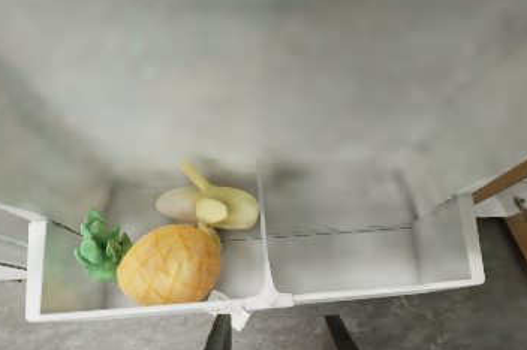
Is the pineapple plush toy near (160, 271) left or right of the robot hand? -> left
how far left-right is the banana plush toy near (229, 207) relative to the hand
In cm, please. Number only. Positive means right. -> -4.9
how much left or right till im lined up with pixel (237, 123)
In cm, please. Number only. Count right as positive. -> -3.7
